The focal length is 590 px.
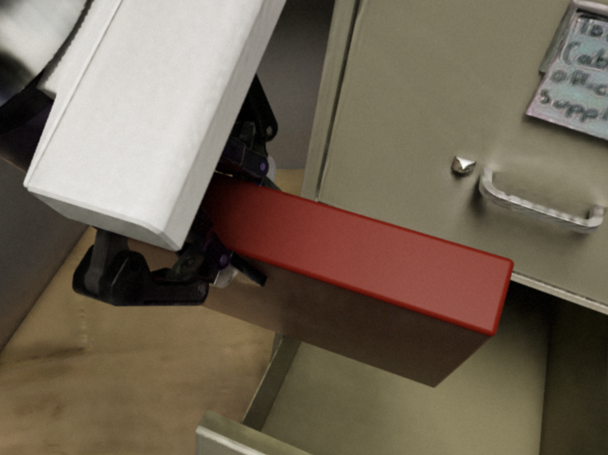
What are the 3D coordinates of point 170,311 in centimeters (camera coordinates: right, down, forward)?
(-22.1, 13.9, 97.3)

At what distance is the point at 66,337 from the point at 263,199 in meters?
0.72

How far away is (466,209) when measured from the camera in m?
0.50

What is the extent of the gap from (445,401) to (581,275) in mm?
328

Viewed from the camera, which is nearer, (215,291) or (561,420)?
(215,291)

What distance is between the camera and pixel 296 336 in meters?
0.52

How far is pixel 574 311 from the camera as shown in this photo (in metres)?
0.79

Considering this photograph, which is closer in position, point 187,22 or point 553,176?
point 187,22

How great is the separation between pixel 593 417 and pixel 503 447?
0.481ft

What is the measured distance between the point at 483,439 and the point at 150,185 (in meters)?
0.71

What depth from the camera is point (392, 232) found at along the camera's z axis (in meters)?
0.30

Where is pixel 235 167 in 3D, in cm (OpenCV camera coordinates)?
(-3.4, -3.0, 29.3)

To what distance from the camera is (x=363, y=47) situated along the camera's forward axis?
1.432 ft

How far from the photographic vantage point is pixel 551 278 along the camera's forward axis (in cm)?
51.5

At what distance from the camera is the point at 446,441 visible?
728 mm

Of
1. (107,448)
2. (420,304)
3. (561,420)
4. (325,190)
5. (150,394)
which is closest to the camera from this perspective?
(420,304)

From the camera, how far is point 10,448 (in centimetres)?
78.7
